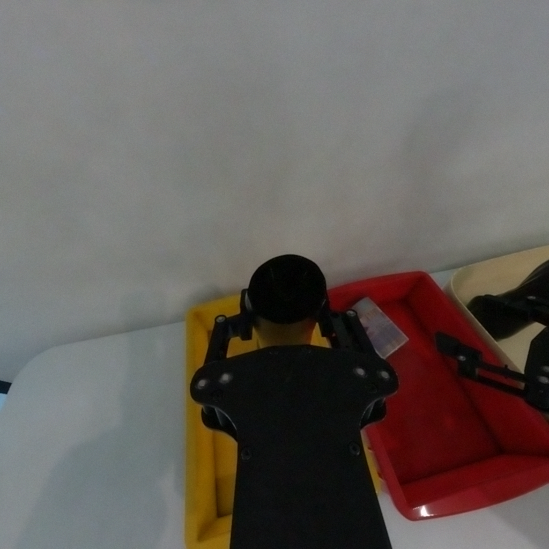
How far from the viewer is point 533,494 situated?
10.22 inches

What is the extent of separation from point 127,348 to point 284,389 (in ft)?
1.229

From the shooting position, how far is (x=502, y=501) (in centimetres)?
20.6

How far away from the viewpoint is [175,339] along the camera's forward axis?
382 millimetres

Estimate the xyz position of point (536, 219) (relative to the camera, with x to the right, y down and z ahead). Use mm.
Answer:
(421, -89, 372)

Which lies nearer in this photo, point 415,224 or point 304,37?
point 304,37

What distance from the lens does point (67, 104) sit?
15.3 cm

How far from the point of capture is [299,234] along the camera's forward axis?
0.293 m

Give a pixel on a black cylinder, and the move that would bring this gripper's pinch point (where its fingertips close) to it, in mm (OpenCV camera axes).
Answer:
[276,296], offset (-6, -6, -35)

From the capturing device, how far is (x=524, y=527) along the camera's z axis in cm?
24.6

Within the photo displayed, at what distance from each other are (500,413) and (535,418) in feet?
0.121

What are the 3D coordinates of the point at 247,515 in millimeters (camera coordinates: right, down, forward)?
(-8, 70, 67)

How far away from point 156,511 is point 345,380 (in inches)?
12.66

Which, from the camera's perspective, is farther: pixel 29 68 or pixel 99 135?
pixel 99 135

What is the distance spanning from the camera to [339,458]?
0.077 metres

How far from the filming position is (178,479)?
0.278 meters

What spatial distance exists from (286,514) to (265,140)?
0.224 metres

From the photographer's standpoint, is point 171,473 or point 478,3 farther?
point 171,473
